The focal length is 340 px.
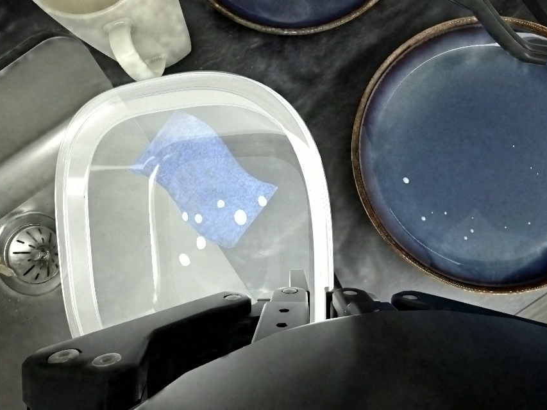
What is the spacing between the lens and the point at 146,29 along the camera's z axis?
10.07 inches

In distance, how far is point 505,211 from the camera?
26.9cm

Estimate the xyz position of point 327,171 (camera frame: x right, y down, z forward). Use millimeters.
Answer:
(51, -31, 314)

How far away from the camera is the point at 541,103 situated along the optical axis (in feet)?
0.895

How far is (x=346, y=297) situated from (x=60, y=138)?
50.5cm

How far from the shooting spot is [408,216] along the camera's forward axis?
0.274 metres

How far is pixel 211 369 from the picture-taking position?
0.026m

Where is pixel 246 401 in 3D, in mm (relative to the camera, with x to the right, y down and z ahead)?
(-1, 11, 19)

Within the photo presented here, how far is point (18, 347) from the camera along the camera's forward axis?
491 millimetres

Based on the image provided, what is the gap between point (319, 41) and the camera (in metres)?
0.321

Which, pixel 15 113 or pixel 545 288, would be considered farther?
pixel 15 113

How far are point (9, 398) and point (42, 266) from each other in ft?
0.597

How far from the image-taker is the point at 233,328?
10.3 cm

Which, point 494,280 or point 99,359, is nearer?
point 99,359

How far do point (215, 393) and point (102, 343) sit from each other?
0.067 metres

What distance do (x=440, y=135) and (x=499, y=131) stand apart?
0.161ft

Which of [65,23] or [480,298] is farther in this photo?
[480,298]

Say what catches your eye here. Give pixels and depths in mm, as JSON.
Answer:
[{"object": "metal sink strainer", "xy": [25, 250], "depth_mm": 517}]
